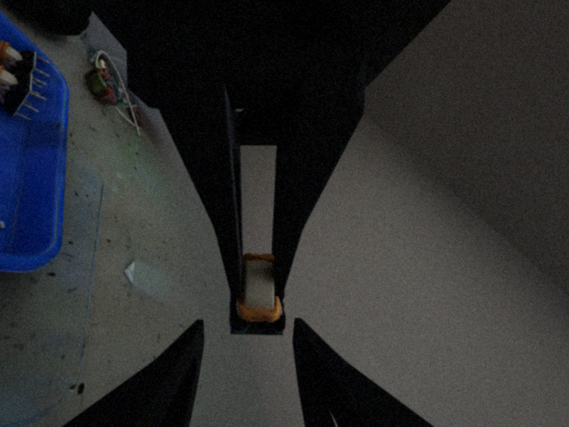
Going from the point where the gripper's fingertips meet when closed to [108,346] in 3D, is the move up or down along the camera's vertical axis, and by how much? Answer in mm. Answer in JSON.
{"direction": "down", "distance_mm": 80}

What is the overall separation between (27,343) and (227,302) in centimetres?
49.9

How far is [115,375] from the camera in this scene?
19.6 cm

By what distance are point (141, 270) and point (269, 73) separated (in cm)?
32.5

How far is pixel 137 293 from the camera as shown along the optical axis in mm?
266

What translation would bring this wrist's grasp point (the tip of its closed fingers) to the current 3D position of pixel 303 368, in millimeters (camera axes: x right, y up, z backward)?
(24, -6, 12)

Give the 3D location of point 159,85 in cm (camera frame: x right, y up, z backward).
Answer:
(-3.5, 3.5, -5.7)

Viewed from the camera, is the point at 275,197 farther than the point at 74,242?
No

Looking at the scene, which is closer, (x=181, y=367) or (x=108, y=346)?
(x=181, y=367)

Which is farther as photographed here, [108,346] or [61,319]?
[108,346]

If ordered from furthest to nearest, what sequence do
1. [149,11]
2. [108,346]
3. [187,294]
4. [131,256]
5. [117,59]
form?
[117,59] → [187,294] → [131,256] → [108,346] → [149,11]

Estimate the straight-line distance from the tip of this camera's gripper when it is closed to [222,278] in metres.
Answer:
0.593

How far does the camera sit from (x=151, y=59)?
58 mm

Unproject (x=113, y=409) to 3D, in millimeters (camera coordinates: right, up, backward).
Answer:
(-38, -43, -44)

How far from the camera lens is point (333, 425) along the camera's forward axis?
7.8cm

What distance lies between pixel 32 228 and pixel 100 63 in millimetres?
362

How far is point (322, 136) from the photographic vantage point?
0.070m

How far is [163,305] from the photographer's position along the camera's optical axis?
0.312 m

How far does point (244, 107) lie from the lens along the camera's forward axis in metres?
0.080

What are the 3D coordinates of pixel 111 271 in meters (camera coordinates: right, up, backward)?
(-0.207, -0.069, -0.235)

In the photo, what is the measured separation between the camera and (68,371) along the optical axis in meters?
0.155

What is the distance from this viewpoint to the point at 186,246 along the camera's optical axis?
0.474m

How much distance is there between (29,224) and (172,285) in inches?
9.52

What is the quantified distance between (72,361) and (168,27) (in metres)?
0.250

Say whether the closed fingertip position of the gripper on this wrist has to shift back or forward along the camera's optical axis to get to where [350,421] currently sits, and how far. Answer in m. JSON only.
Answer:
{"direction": "back", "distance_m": 0.050}

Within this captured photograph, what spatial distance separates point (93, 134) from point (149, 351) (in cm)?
31.2

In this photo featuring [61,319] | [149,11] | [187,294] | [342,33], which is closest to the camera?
[149,11]
